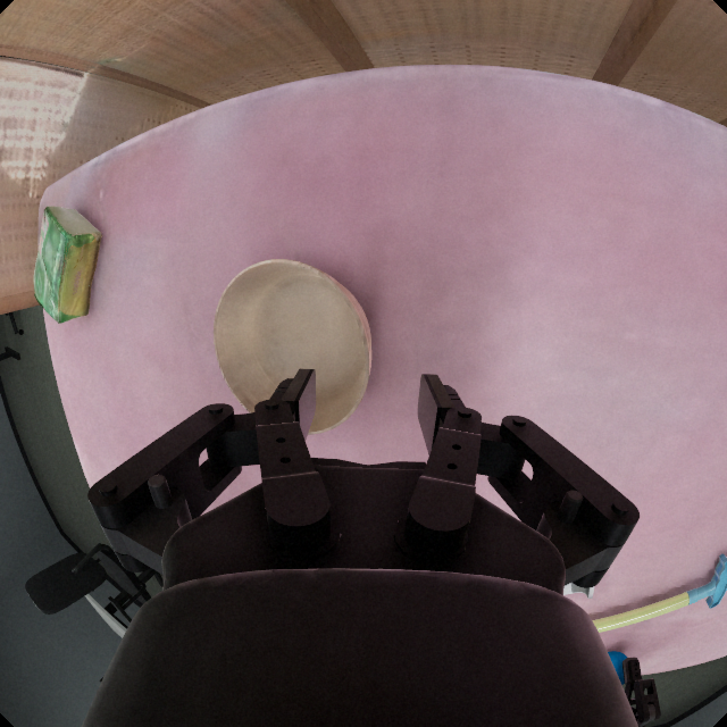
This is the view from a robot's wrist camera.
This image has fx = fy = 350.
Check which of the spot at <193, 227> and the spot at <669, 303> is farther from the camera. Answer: Probably the spot at <193, 227>.
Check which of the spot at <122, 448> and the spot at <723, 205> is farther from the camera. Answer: Probably the spot at <122, 448>.
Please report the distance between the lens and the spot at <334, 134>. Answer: 212 millimetres from the camera.
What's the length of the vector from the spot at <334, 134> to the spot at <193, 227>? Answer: 153 millimetres
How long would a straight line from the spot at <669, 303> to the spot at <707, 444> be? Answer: Just about 133 millimetres.
